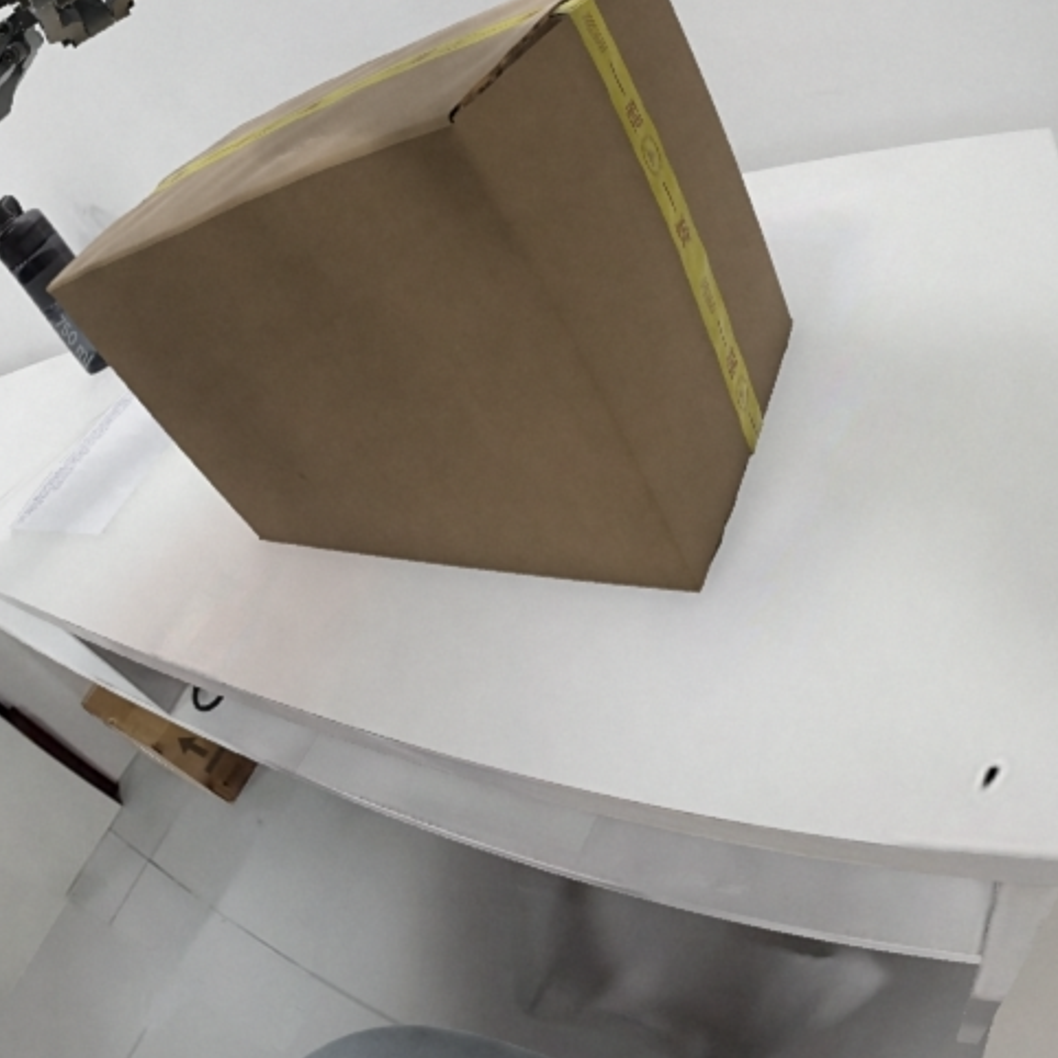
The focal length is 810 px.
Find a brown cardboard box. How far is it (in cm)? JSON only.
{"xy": [376, 378], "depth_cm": 26.3}
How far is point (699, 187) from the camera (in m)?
0.275
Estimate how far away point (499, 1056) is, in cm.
56.9
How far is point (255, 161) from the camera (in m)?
0.259
